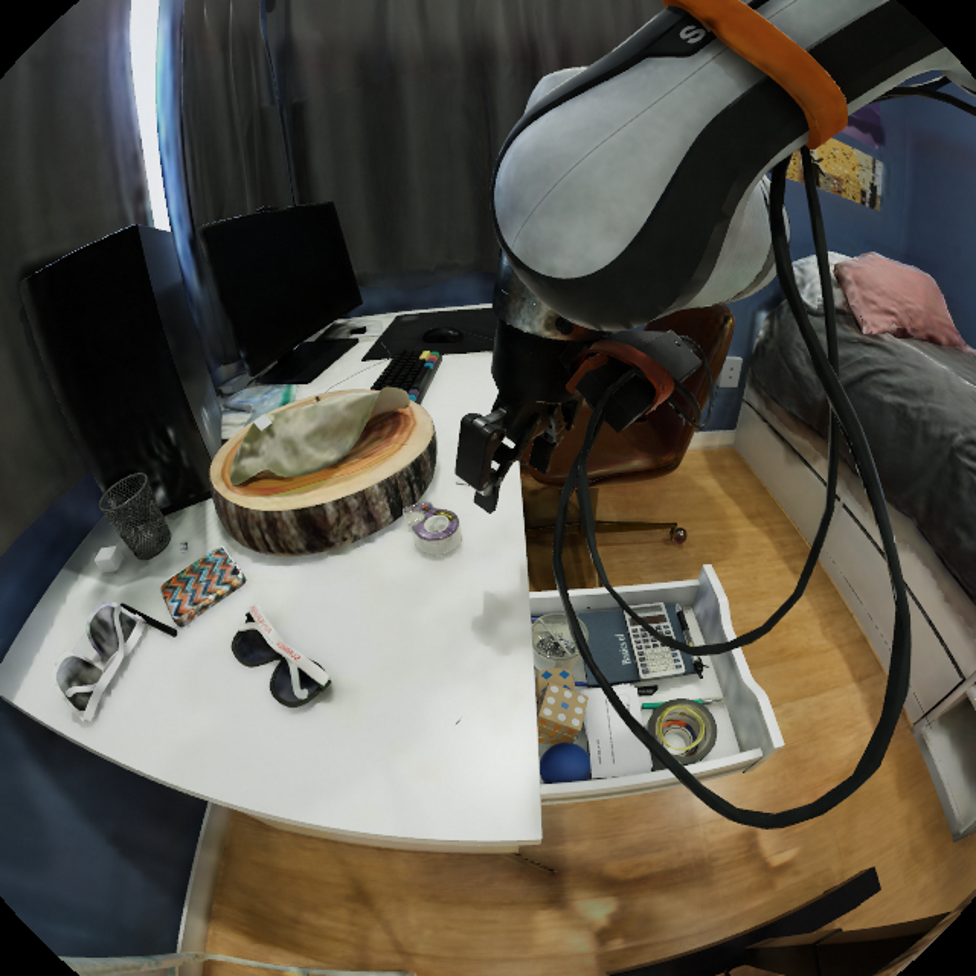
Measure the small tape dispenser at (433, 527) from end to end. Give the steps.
Real span: about 5.4 cm
Endpoints: (412, 533), (459, 521)
Span in pixels = sqrt((459 - 412)^2 + (533 - 521)^2) = 49 px
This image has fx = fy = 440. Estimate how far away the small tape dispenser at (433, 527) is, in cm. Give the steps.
Depth = focal length * real span / span in pixels = 440 * 5.4 / 49 = 48.5 cm
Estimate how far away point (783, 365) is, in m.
1.43
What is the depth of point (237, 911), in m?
0.56
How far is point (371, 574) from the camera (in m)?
0.47
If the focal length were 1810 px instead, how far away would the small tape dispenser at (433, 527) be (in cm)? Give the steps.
Depth = focal length * real span / span in pixels = 1810 * 5.4 / 49 = 199.5 cm
